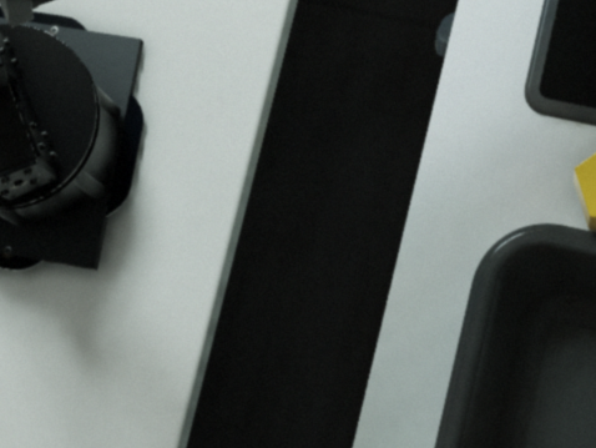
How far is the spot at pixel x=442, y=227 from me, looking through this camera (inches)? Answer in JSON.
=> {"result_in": 38.4}
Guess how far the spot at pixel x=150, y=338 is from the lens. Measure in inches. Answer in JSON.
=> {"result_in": 43.5}
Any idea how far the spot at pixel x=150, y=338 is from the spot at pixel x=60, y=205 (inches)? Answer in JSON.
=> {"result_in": 3.6}
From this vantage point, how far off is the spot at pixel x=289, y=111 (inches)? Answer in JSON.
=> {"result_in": 61.6}
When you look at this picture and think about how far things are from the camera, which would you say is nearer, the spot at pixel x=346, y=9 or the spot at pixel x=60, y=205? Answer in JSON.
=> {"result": "spot at pixel x=60, y=205"}
